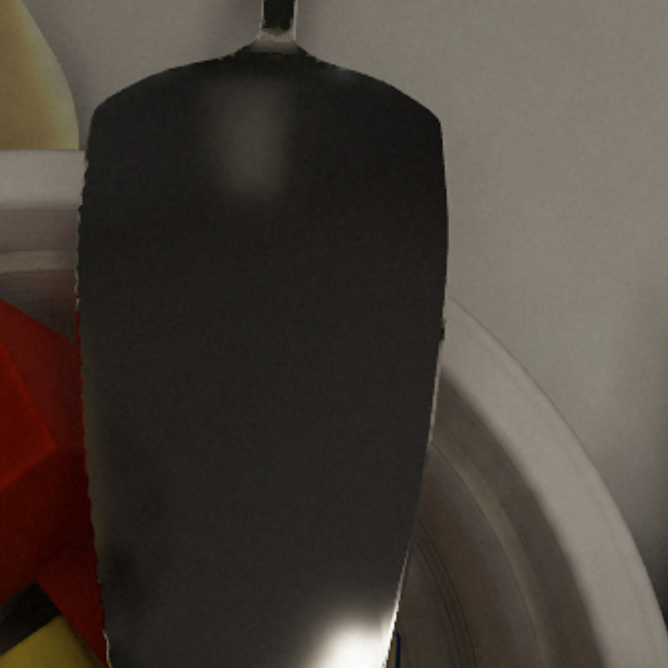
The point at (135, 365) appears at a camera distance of 82 mm.
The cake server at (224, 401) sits 80 mm from the camera.
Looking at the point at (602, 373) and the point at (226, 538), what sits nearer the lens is the point at (226, 538).
